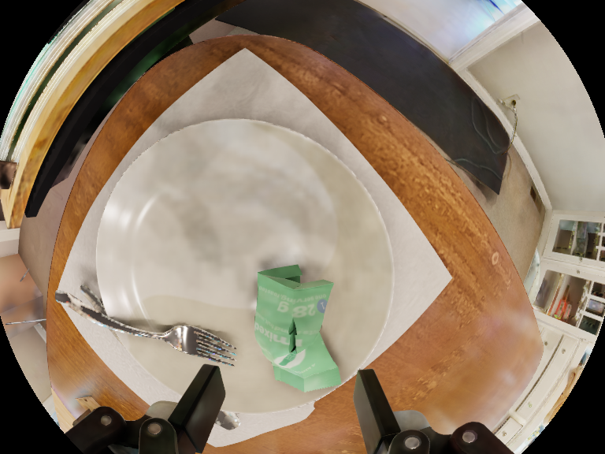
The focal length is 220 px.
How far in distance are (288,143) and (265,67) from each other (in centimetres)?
8.5

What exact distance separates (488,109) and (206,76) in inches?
74.20

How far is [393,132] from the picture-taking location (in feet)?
0.518

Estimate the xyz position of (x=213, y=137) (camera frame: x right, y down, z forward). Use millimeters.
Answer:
(-56, -56, 120)

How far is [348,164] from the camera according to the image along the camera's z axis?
15.4 centimetres

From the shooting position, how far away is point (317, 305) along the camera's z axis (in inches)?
4.67

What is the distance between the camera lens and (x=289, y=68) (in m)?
0.146

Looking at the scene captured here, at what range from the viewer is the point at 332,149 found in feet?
0.498

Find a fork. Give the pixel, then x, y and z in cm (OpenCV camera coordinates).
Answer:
(180, 336), at (-9.5, 8.5, 13.6)

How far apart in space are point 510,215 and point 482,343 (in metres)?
1.650

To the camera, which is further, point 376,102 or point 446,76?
point 446,76

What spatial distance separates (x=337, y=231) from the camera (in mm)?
141

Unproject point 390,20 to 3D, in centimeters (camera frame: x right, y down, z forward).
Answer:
(60.1, -141.5, 91.5)

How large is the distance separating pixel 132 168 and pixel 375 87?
1187 mm

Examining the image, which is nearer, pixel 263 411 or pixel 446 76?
pixel 263 411

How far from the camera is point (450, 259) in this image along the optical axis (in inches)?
6.73

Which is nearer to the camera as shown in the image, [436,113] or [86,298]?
[86,298]

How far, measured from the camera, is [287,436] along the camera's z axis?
0.558 feet
